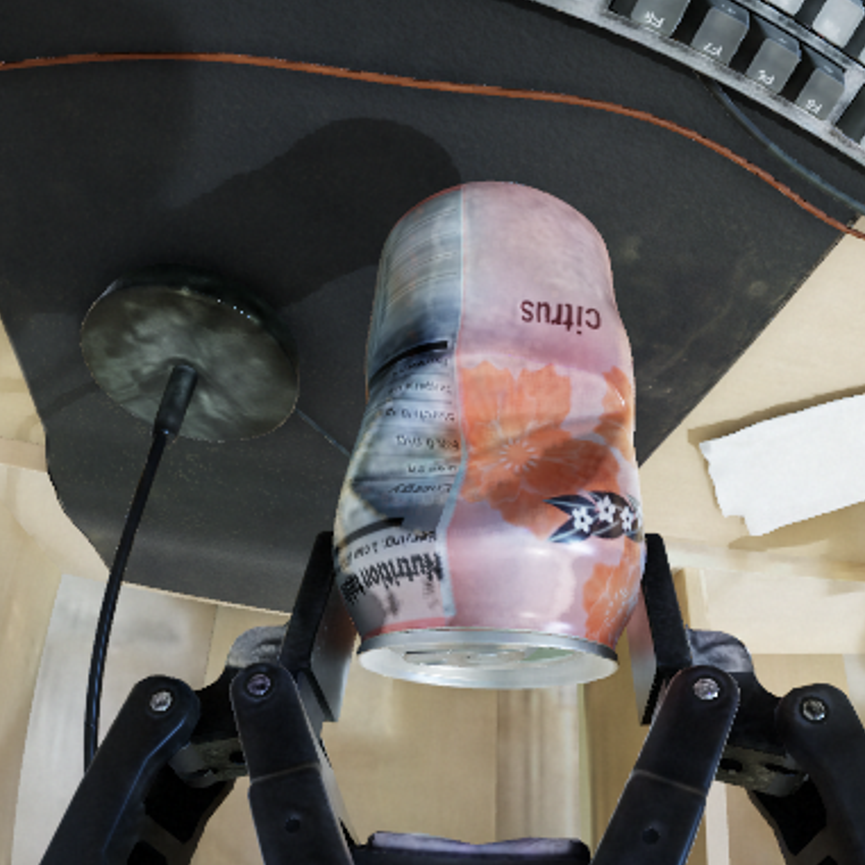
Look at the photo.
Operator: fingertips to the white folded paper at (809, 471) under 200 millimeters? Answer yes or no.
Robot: no
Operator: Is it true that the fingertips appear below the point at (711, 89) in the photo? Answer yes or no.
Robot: yes
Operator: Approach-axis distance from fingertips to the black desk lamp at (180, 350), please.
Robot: 148 millimeters
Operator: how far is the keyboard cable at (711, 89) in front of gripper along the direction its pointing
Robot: 120 millimeters
